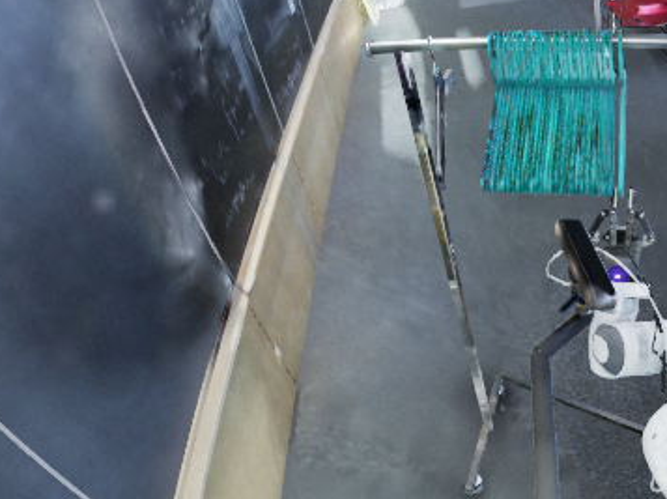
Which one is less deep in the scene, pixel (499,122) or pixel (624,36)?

pixel (624,36)

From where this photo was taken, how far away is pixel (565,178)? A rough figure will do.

98 cm

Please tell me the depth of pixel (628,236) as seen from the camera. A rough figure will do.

97 cm

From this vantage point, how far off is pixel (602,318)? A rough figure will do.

100 cm

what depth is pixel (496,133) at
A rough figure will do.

107 cm

